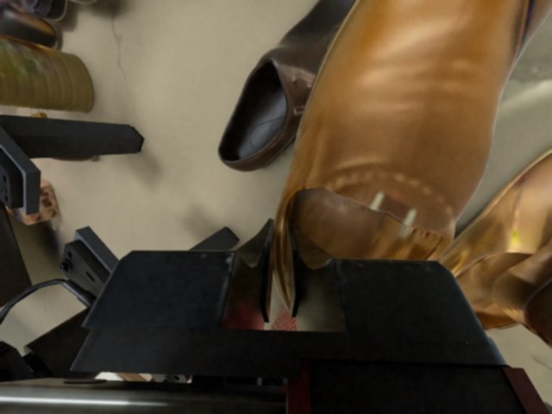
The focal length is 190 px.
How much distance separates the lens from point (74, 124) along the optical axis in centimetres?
32.2

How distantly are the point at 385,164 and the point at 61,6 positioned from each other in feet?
2.15

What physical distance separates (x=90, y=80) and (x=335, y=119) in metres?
0.58

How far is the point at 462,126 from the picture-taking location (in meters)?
0.07

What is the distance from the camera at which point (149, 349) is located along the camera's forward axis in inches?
1.00

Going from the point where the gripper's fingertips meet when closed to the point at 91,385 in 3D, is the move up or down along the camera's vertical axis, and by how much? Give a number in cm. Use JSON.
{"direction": "down", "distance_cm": 1.8}

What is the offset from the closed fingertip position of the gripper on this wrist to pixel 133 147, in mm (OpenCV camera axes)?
(-305, -135, 261)

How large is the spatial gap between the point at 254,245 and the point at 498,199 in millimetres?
280

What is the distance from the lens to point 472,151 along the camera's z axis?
7.2cm

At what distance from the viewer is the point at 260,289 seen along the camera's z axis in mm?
81

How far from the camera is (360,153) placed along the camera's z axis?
0.08m

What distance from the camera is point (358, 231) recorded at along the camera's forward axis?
145 millimetres

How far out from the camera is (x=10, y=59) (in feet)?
1.06

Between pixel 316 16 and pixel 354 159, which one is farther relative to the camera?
pixel 316 16

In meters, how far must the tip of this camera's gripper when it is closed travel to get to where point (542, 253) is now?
0.24

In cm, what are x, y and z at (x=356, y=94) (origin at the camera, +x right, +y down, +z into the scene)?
(4.1, -5.7, 9.6)

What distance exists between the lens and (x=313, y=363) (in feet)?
0.08

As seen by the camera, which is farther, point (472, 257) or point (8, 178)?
point (8, 178)

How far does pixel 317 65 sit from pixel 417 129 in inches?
6.47

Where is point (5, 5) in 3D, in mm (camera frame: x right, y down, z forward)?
(-489, -364, 345)

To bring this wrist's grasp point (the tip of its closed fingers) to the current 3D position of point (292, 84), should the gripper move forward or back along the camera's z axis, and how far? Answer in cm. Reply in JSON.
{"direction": "forward", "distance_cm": 4.9}

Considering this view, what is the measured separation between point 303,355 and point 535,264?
0.28m

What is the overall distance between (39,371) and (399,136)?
0.30 m

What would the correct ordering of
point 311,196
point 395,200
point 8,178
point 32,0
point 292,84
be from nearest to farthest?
1. point 395,200
2. point 311,196
3. point 292,84
4. point 8,178
5. point 32,0

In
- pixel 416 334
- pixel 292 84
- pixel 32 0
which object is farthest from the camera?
pixel 32 0

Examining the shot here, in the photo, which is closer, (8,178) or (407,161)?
(407,161)

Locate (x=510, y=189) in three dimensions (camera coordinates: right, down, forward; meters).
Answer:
(0.247, -0.019, 0.202)
